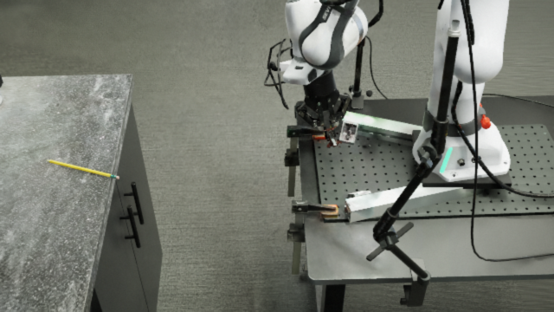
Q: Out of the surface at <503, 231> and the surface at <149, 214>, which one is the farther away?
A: surface at <149, 214>
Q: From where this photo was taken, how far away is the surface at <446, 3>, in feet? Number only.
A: 4.5
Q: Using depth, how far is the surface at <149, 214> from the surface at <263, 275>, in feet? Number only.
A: 1.7
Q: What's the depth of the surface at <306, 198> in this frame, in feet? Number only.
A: 5.2
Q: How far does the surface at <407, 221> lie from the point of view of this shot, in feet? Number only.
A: 5.0
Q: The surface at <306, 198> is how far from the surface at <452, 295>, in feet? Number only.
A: 3.2
